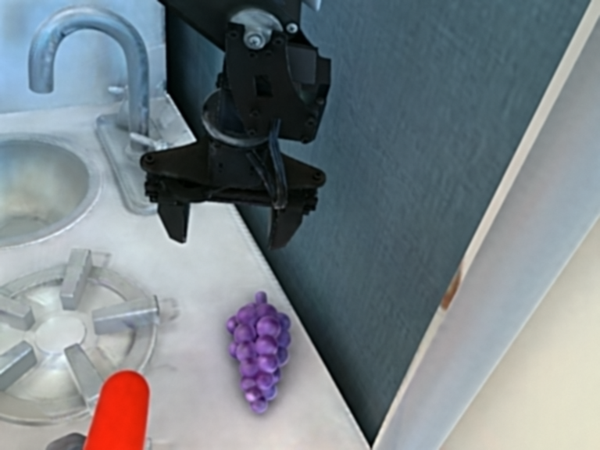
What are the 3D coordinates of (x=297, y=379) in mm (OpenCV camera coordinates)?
(-2, 111, 406)

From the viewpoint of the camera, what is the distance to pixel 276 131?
0.25 metres

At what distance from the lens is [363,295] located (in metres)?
0.40

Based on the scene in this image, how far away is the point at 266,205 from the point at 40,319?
204 millimetres

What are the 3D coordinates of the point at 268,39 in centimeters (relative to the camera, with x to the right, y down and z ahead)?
(-1.2, -6.9, 20.9)

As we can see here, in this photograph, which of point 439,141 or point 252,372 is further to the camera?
point 252,372

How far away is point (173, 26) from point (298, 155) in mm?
352

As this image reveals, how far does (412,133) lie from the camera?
12.37 inches

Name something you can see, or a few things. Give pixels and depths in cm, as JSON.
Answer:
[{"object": "red sausage", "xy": [123, 402], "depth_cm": 24.6}, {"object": "purple grapes", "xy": [269, 334], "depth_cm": 39.2}, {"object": "tap handle", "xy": [162, 144], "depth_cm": 49.6}]

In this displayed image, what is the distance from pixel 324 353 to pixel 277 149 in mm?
281

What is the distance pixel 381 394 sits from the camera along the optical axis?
1.346 feet

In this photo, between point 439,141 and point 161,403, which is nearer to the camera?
point 439,141

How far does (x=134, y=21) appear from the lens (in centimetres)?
57.4

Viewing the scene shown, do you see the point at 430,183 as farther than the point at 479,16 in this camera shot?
Yes

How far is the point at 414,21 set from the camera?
293mm

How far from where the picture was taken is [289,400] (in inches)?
15.47

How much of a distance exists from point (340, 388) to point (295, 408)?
93 millimetres

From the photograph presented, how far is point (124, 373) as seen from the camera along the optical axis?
259 millimetres
